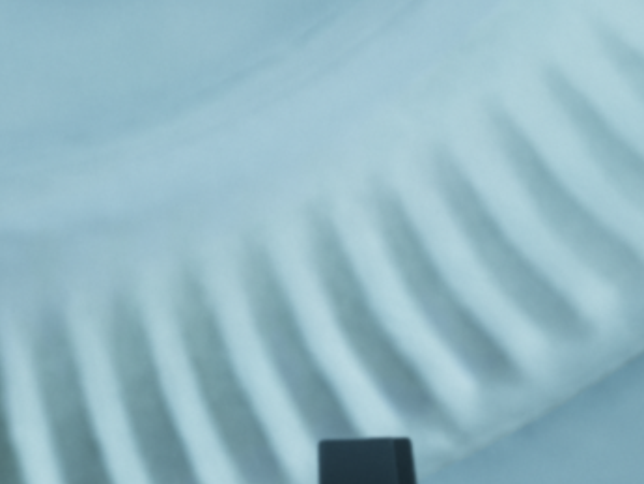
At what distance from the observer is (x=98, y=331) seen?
0.237 m

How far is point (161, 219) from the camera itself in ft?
0.774

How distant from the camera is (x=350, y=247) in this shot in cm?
23.1

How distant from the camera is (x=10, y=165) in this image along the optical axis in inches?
9.06

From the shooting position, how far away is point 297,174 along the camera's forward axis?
23.2 centimetres

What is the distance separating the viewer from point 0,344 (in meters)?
0.238

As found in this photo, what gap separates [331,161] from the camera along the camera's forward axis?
9.09 inches

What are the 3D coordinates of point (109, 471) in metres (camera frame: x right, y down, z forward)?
(-0.022, 0.024, 0.240)

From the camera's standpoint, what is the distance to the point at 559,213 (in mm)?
222

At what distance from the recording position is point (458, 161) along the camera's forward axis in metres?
0.226
